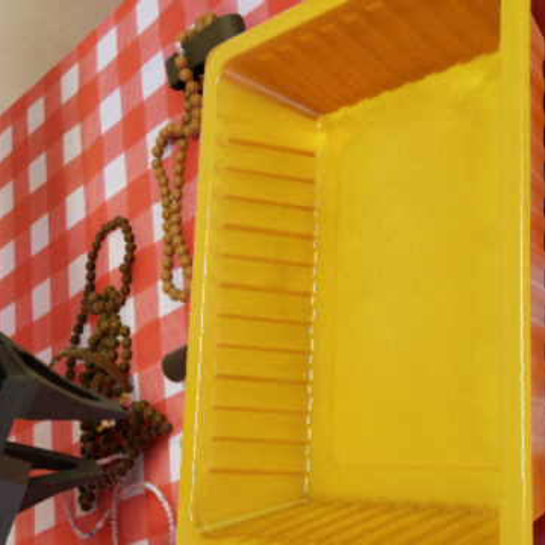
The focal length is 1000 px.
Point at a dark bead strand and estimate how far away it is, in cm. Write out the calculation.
Location: (123, 221)
Edges: (103, 313), (116, 216)
Apparent size = sqrt((116 - 103)**2 + (313 - 216)**2) = 98 px
Physical size ~ 6.6 cm
Distance from the camera = focal length * physical size / apparent size = 1000 * 6.6 / 98 = 67.3 cm
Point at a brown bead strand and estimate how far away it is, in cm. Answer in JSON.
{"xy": [171, 242], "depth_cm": 62.6}
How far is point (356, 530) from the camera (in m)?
0.418
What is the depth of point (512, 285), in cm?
34.9
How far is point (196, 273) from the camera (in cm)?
49.9
